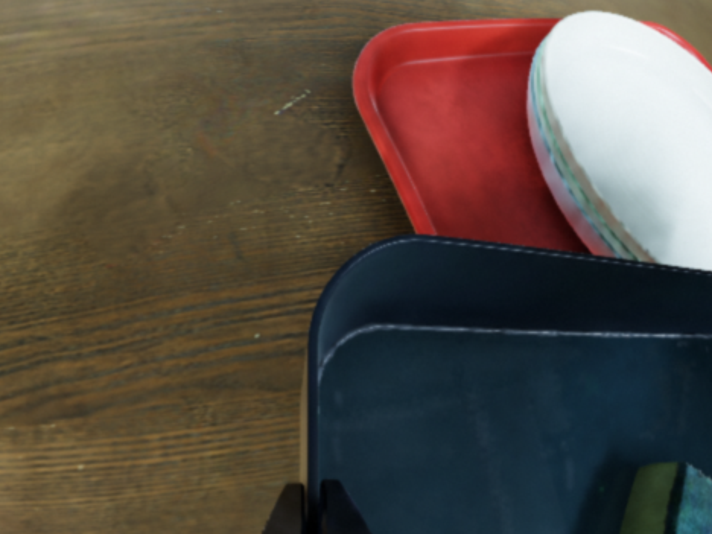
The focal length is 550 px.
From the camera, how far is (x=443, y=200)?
9.48 inches

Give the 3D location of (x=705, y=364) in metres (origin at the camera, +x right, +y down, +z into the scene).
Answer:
(0.114, 0.030, 0.154)

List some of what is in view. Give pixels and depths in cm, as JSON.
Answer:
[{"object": "white plate", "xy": [650, 107], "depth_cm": 29.0}]

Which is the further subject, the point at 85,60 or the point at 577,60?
the point at 577,60

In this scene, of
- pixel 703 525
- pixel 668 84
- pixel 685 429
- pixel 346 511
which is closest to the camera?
pixel 346 511

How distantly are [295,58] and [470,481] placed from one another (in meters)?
0.210

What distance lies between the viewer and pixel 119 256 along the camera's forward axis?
0.644ft

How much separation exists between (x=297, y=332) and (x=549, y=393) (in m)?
0.100

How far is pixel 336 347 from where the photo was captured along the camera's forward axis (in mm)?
123

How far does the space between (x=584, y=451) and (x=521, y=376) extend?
2.7 cm

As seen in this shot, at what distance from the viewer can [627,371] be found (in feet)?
0.473

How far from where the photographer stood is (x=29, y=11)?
22.9 cm

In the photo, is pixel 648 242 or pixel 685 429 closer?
pixel 685 429

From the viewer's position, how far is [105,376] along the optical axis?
17.9 cm

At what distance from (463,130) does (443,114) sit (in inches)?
0.47

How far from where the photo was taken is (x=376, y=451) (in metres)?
0.117

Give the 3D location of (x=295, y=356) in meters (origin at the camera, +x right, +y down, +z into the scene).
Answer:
(-0.022, 0.033, 0.200)

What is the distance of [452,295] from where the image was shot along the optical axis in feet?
0.397
